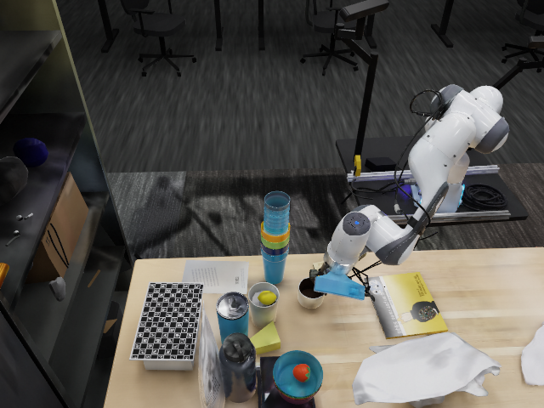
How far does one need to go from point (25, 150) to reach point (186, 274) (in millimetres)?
728

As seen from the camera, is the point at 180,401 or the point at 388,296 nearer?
the point at 180,401

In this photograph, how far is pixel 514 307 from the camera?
4.805ft

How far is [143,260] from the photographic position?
158.3cm

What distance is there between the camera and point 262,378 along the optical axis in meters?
1.207

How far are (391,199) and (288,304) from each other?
2.087 feet

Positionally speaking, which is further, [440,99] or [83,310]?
[83,310]

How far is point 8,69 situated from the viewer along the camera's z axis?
1.476m

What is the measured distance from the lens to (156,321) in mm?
1281

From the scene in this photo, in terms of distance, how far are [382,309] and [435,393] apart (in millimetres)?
350

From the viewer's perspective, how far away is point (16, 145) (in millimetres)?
1646

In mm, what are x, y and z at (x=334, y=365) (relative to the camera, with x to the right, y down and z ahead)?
(175, 451, 1302)

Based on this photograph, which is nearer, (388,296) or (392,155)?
(388,296)

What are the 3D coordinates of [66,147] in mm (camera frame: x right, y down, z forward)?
(-786, -216, 1780)

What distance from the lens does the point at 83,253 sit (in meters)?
1.913

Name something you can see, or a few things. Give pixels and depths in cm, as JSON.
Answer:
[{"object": "white napkin", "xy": [422, 363], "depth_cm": 118.9}, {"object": "checkered board", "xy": [174, 323], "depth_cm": 127.8}, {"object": "yellow book", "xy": [405, 296], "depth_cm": 147.5}, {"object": "wedge block", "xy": [269, 341], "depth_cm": 131.6}, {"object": "silver-grey bag", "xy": [214, 398], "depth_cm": 109.5}]

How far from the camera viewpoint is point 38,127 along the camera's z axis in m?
1.860

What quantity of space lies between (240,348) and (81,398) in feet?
3.629
